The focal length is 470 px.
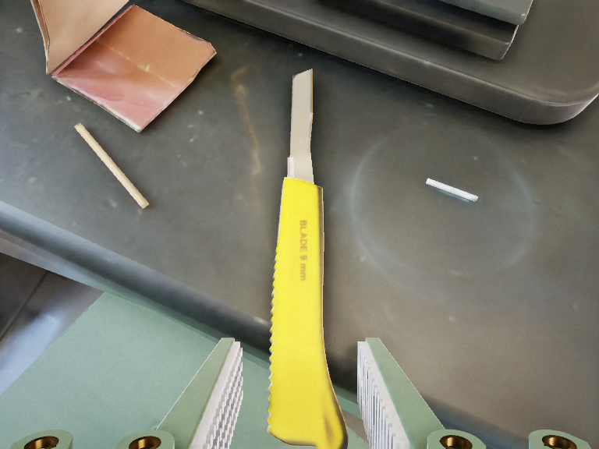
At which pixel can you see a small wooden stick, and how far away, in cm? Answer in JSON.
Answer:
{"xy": [130, 187], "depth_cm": 21.7}

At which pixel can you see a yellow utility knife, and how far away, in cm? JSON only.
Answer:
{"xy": [299, 406], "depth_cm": 17.2}

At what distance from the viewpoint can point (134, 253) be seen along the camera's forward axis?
0.680ft

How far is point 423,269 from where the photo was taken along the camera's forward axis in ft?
0.671

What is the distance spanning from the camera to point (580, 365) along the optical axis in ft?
0.618

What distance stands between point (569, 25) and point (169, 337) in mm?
563

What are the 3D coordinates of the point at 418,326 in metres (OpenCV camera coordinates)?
(0.049, 0.042, 0.195)

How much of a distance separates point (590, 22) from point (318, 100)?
0.139 meters

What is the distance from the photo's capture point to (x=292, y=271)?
0.635 feet

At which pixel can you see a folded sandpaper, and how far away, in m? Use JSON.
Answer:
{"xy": [150, 51], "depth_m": 0.249}

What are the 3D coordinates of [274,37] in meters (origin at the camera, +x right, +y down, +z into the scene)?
(-0.013, -0.102, 0.258)

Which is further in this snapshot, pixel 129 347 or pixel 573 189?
pixel 129 347

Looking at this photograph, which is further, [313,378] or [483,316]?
[483,316]

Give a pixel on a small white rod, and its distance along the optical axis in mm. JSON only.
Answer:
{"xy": [441, 185], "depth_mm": 218}

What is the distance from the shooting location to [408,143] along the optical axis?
0.756 ft

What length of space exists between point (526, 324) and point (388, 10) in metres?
0.152

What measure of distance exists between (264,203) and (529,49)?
0.147 metres

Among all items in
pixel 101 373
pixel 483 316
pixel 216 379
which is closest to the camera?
pixel 216 379

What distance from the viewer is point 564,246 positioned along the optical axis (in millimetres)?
209

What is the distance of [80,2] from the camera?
216 millimetres

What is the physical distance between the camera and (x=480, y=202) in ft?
0.714
